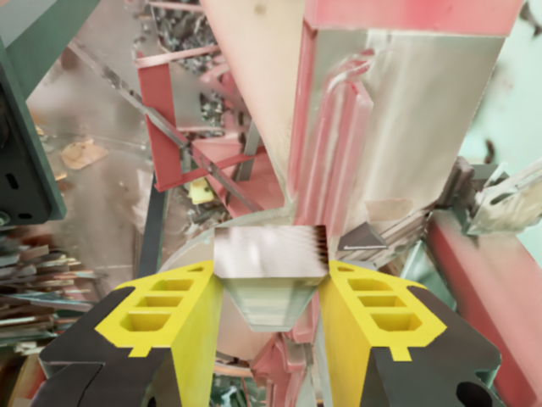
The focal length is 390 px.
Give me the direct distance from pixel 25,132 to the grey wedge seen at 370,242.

31.2 centimetres

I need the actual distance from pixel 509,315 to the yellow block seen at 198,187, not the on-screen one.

114.6 centimetres

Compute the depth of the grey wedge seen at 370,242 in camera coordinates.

39.3 centimetres

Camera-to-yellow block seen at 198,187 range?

136.8 centimetres

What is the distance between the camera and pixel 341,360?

10.7 centimetres

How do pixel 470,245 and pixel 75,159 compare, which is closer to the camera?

pixel 470,245

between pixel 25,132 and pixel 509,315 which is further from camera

pixel 509,315

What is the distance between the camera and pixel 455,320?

9.0 centimetres

